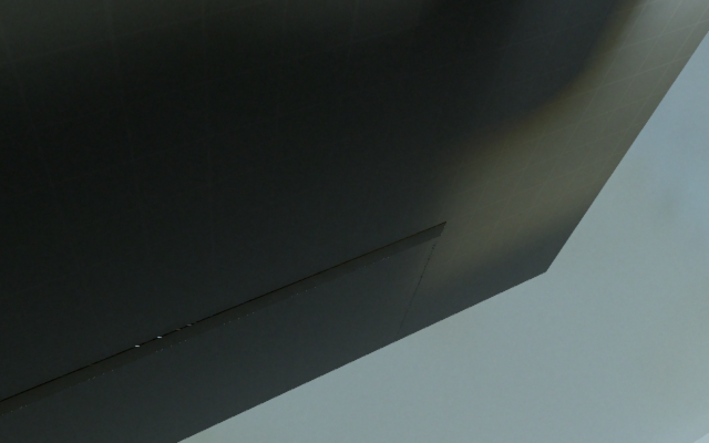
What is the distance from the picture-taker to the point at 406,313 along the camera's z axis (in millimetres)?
2851
